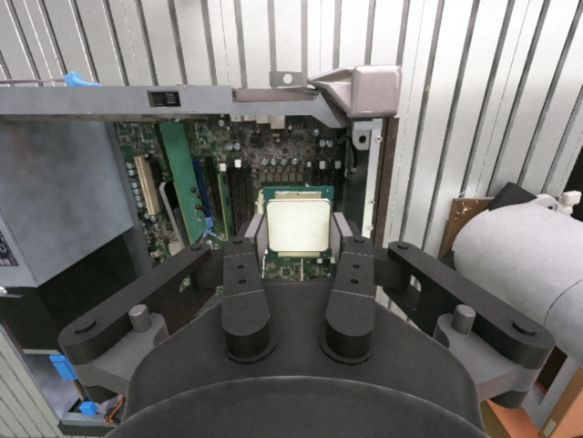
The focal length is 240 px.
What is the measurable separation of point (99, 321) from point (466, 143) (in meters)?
0.426

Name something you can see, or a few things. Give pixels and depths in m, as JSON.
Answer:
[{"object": "cpu", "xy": [304, 213], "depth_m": 0.154}, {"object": "memory module", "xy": [225, 189], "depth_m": 0.333}, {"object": "graphics card", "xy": [188, 214], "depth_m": 0.303}]

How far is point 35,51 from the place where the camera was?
30.9 cm

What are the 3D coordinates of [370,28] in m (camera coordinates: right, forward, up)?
(0.099, 0.299, 0.239)

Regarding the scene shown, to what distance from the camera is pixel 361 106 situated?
6.48 inches

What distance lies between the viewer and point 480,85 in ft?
1.011

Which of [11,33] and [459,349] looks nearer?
[459,349]

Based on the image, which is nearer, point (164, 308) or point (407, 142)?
point (164, 308)

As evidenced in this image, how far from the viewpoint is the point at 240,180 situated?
0.339m

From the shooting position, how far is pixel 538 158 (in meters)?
0.340

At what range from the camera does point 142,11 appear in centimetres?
30.0

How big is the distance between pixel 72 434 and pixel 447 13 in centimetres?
75.3

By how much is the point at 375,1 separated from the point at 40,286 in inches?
19.32

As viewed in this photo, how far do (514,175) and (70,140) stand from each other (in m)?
0.594

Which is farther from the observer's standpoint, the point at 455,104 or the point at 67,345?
the point at 455,104

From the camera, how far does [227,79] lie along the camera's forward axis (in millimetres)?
315

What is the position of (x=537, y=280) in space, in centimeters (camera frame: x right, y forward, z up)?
(27.2, 26.3, -6.8)

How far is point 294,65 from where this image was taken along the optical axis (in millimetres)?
306
